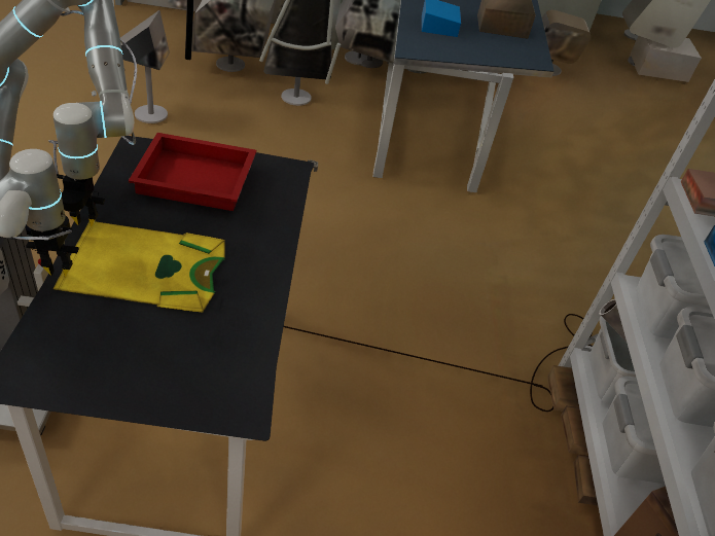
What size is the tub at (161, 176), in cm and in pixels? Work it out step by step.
Actual span ≈ 34.8 cm
Edges: (139, 161), (244, 180)
Apparent span = √((244 - 139)² + (180 - 161)²) = 107 px
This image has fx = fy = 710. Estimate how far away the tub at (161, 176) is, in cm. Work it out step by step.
Depth = focal length × actual span / apparent span = 710 × 34.8 / 107 = 230.9 cm
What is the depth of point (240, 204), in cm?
229.5
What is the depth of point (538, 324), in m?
3.12
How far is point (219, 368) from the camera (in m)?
1.81
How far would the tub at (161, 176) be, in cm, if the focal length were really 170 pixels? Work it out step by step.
Depth = focal length × actual span / apparent span = 170 × 34.8 / 107 = 55.3 cm
